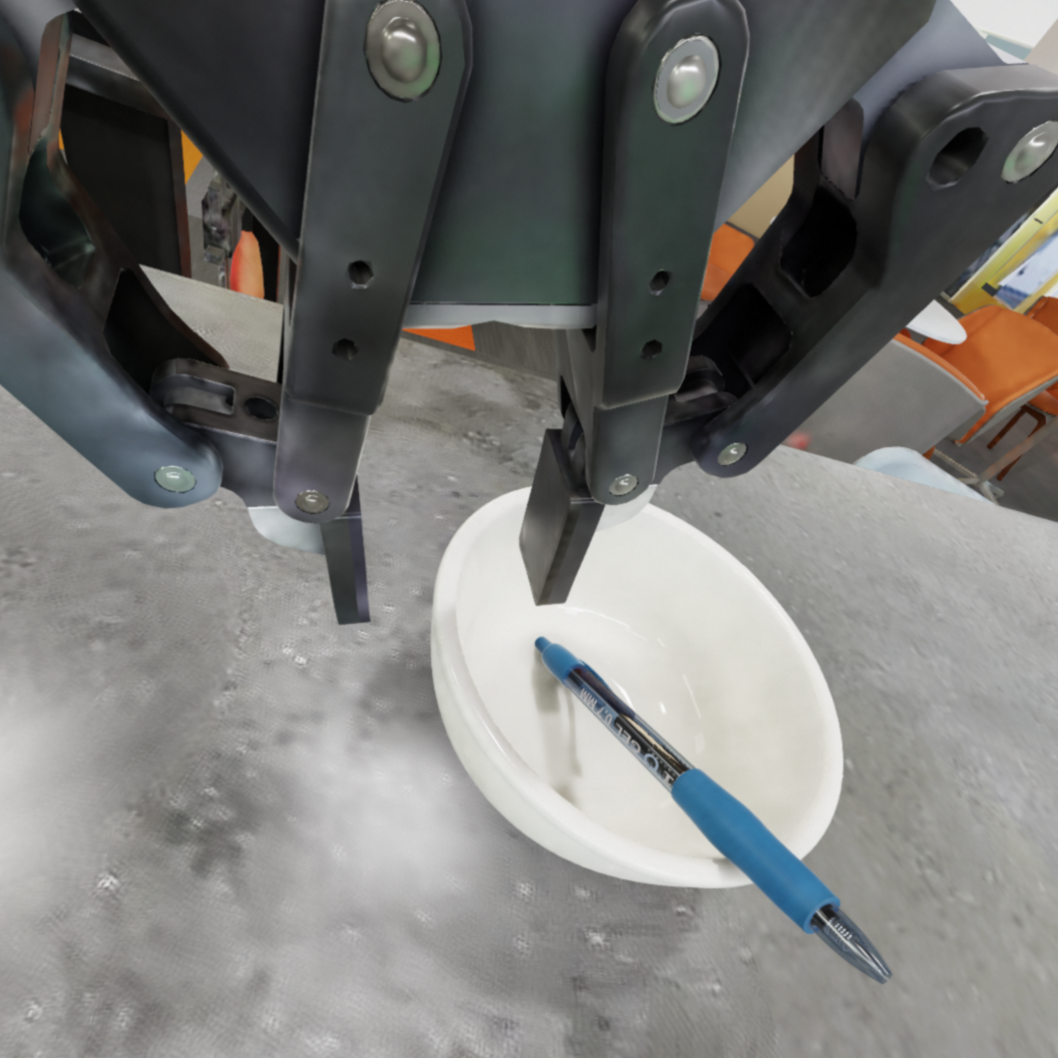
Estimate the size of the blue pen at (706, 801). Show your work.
True span ≈ 13.2 cm
Endpoints: (541, 636), (886, 981)
Span in the image = √((886 − 541)² + (981 − 636)²) = 488 px
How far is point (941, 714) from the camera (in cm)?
30.0
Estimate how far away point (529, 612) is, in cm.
22.2
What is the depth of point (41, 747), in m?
0.15
